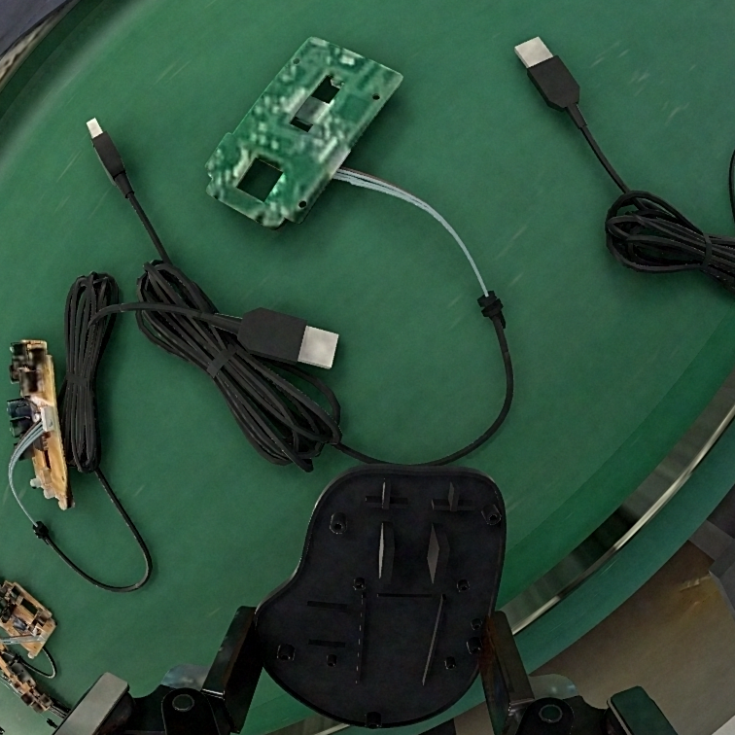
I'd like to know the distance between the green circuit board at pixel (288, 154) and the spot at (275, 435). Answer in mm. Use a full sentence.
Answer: The actual distance between the green circuit board at pixel (288, 154) and the spot at (275, 435) is close to 99 millimeters.
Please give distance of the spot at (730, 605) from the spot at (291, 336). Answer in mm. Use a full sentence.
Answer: The 3D distance between the spot at (730, 605) and the spot at (291, 336) comes to 310 millimeters.
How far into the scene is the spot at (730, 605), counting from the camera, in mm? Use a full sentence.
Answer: The spot at (730, 605) has a depth from the camera of 154 millimeters.
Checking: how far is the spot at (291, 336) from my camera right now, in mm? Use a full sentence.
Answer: From where the picture was taken, the spot at (291, 336) is about 135 millimeters away.
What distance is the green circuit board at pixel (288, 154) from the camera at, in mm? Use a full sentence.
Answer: From the lens, the green circuit board at pixel (288, 154) is about 127 millimeters away.
